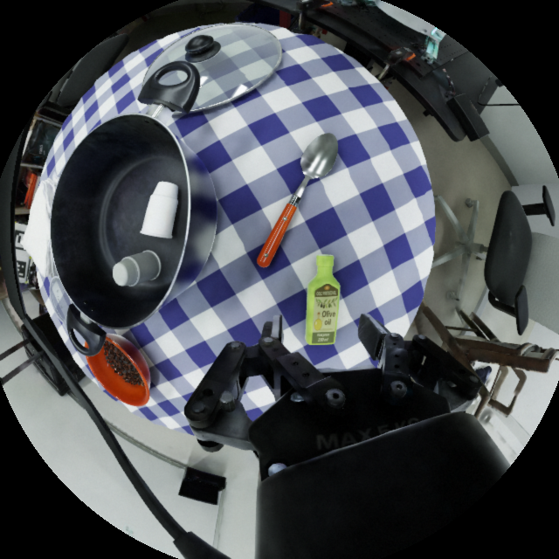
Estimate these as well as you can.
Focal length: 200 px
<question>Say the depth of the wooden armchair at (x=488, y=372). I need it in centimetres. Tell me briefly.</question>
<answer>Looks like 57.3 cm.</answer>
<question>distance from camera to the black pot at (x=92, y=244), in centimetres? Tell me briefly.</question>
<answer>The depth is 23.5 cm.</answer>
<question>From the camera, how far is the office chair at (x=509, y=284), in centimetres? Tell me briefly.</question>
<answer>It's 49.4 cm away.</answer>
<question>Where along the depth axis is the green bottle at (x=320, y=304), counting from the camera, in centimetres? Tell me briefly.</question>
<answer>Depth: 25.1 cm.</answer>
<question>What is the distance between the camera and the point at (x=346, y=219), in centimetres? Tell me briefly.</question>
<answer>Around 25.6 cm.</answer>
